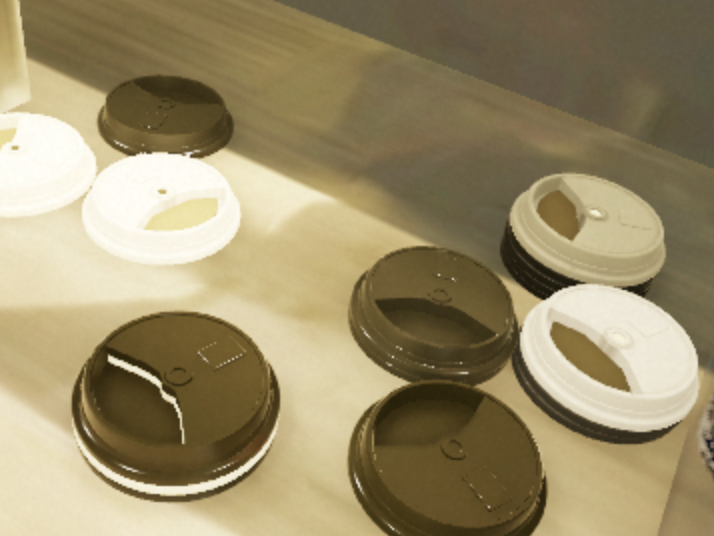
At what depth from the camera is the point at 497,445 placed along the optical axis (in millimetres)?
365

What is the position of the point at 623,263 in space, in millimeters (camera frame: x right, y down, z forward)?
(148, -3, 449)

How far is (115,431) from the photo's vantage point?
322 mm

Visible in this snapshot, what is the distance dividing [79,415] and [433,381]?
16.5cm

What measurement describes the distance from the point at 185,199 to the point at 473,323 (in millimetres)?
188

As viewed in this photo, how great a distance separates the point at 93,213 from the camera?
453mm

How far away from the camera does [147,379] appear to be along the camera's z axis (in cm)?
35.8

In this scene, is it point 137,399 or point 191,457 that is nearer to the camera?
point 191,457

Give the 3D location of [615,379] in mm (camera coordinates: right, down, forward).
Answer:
(129, 56, 401)

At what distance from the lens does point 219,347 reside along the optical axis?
0.365 metres

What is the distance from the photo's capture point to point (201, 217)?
46.5cm

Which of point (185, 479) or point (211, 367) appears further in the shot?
point (211, 367)

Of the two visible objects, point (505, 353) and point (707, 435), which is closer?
point (707, 435)

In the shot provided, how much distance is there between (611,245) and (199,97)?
0.306 meters

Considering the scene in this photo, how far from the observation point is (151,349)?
0.359m

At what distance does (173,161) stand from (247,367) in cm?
18.6

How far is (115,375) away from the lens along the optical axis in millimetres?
357
